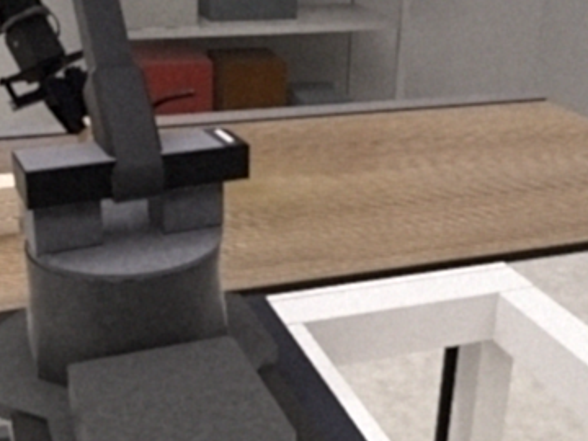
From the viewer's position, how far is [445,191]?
2.697 feet

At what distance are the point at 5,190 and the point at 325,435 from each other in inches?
14.15

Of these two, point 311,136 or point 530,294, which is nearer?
point 530,294

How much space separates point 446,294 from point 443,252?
3.58 inches

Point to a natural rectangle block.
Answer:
[2, 187]

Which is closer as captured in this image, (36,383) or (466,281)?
(36,383)

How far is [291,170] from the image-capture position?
862 millimetres

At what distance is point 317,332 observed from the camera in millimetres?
576

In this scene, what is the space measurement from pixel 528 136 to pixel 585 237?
0.287 metres

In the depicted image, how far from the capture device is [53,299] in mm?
423

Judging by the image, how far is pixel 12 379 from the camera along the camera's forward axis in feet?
1.456

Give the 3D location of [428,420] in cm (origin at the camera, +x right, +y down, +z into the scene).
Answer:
(26.9, 39.9, 175.0)

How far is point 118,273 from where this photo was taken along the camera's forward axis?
411 millimetres

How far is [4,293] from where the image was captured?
23.87 inches

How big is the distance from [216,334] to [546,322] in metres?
0.239

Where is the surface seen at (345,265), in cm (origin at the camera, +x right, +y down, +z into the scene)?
(4.0, 3.4, 66.8)

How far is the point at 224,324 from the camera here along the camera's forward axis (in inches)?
18.57
